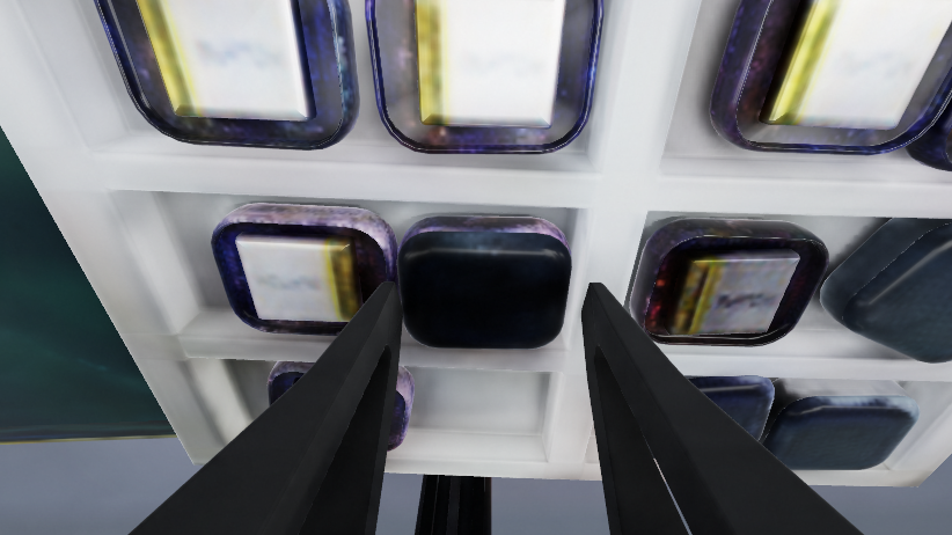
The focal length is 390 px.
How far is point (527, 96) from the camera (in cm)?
8.1
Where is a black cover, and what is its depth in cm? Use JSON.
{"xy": [466, 273], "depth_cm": 9.9}
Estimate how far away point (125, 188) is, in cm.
9.2
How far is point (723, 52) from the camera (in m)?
0.088
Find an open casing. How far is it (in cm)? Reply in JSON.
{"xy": [503, 81], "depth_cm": 8.0}
